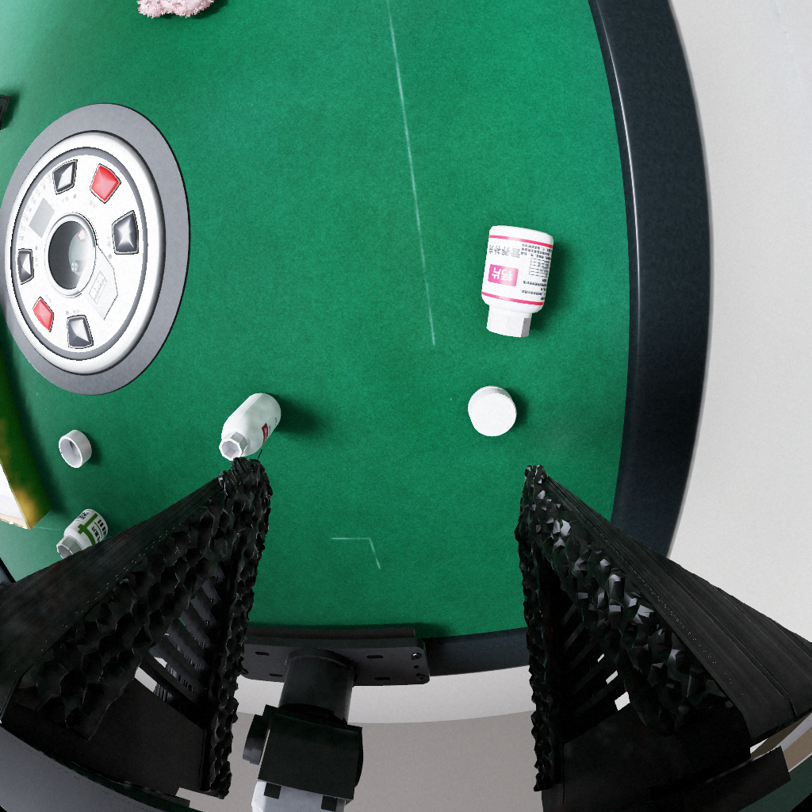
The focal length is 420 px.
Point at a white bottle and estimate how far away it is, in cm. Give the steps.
Position in the image: (245, 423)
Edge pixels: (233, 412), (264, 443)
Size in the image = sqrt((264 - 233)**2 + (443 - 412)**2) = 44 px
Real size ~ 2.6 cm
Distance from the camera = focal length * real size / size in the image = 420 * 2.6 / 44 = 24.8 cm
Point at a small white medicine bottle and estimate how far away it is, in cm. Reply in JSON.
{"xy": [516, 261], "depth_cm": 20.0}
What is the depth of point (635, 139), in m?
0.190
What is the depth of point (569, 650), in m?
0.069
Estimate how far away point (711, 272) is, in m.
0.224
